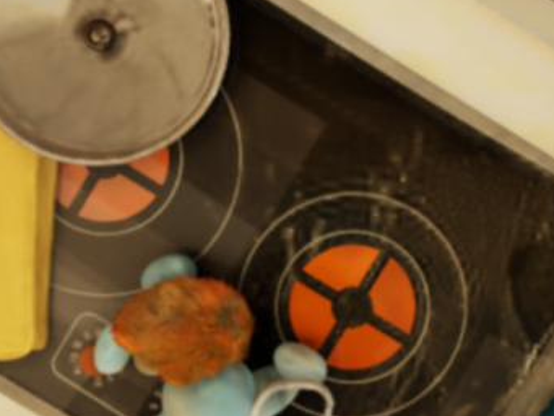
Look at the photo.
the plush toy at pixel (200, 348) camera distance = 180 millimetres
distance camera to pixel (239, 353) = 199 millimetres
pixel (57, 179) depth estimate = 210 millimetres
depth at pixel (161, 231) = 210 millimetres
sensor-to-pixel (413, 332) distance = 209 millimetres
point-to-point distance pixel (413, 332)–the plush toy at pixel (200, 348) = 85 millimetres
